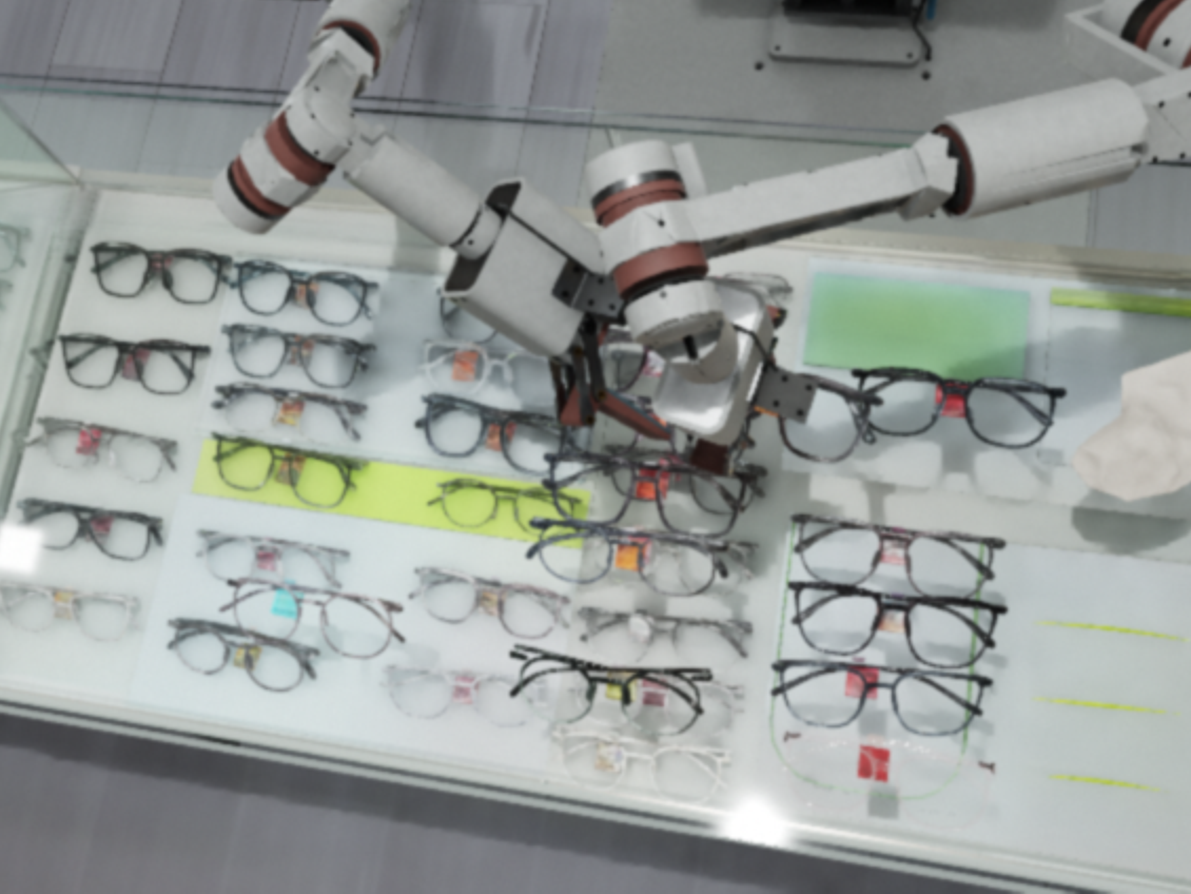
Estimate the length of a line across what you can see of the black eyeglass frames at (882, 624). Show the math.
Physical size ≈ 12.8 cm
Opposite edges: (797, 615), (990, 637)
Apparent size = √((990 - 797)² + (637 - 615)²) = 194 px
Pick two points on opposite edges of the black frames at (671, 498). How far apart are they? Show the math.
Physical size ≈ 15.0 cm
Opposite edges: (540, 482), (743, 507)
Apparent size = √((743 - 540)² + (507 - 482)²) = 205 px
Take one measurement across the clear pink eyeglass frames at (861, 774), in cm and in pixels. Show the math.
Physical size ≈ 13.7 cm
Opposite edges: (782, 761), (994, 797)
Apparent size = √((994 - 782)² + (797 - 761)²) = 215 px
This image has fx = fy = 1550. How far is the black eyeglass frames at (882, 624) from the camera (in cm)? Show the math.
Distance = focal length · physical size / apparent size = 1550 · 12.8 / 194 = 102.3 cm
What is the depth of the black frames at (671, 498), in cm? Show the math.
Distance = focal length · physical size / apparent size = 1550 · 15.0 / 205 = 113.4 cm
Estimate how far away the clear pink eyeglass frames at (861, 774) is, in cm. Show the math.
Distance = focal length · physical size / apparent size = 1550 · 13.7 / 215 = 98.8 cm
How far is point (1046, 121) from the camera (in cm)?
77.1
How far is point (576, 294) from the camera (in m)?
0.990
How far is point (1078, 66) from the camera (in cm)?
89.7
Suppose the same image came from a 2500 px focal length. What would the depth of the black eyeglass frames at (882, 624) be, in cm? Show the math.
Distance = focal length · physical size / apparent size = 2500 · 12.8 / 194 = 164.9 cm
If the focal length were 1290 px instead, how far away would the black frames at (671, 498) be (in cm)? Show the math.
Distance = focal length · physical size / apparent size = 1290 · 15.0 / 205 = 94.4 cm
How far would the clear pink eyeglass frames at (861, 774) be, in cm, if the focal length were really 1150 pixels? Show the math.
Distance = focal length · physical size / apparent size = 1150 · 13.7 / 215 = 73.3 cm
